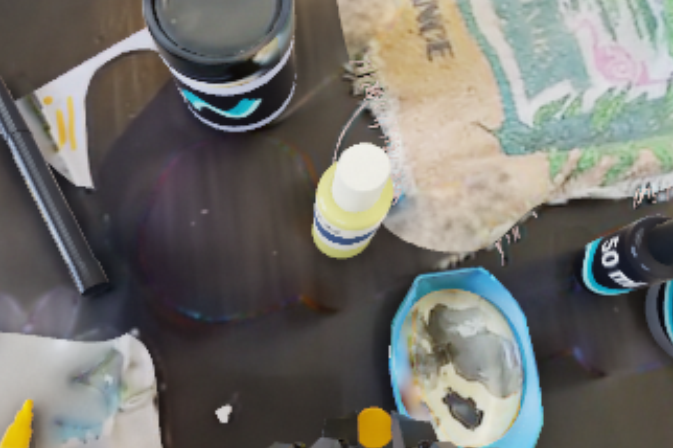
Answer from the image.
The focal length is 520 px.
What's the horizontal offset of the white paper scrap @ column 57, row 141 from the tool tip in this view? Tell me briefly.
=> Best guess: 0.182 meters to the left.
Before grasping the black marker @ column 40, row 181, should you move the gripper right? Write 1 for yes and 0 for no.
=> 0
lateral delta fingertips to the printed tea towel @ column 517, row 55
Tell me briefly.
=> Around 0.097 meters to the right.
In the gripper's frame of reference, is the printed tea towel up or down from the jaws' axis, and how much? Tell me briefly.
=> 0.197 meters up in the tool frame.
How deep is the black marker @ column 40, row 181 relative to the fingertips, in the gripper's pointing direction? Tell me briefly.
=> The black marker @ column 40, row 181: 0.061 meters.
